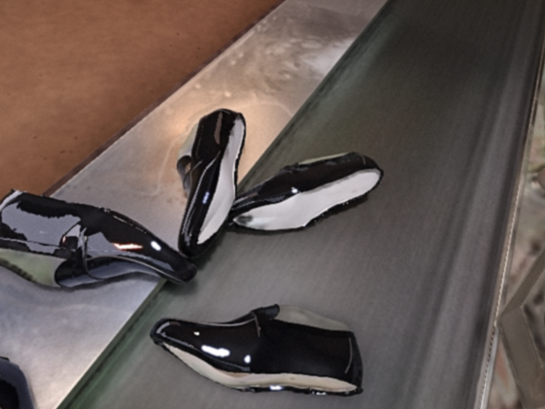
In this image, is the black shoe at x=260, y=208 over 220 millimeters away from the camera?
yes
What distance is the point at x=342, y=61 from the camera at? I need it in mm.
Estimated at 739 millimeters.
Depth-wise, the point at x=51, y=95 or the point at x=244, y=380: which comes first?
The point at x=244, y=380, I think.
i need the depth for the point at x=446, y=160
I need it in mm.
It's about 619 millimeters away.
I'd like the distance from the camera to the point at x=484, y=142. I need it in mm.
657 millimeters from the camera.
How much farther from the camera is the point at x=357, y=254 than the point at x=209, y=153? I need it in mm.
It's 82 millimeters deeper.
